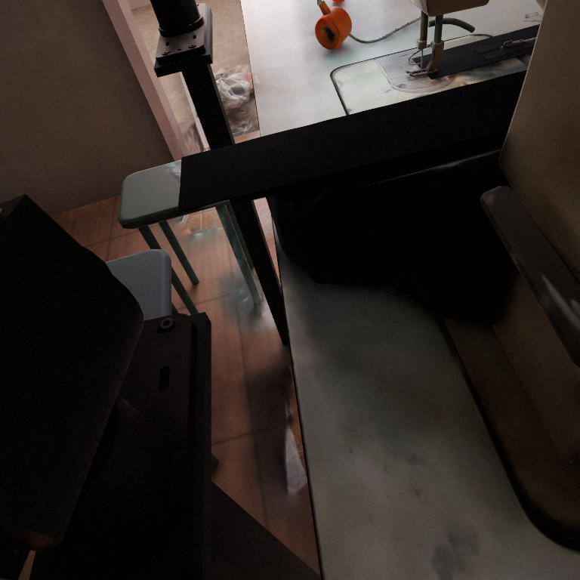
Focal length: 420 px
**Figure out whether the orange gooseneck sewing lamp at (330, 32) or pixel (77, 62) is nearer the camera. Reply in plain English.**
The nearer to the camera, of pixel (77, 62) and the orange gooseneck sewing lamp at (330, 32), is the orange gooseneck sewing lamp at (330, 32).

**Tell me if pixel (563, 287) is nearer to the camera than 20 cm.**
yes

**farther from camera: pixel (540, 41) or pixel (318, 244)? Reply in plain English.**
Depth comparison of pixel (540, 41) and pixel (318, 244): the farther is pixel (318, 244).

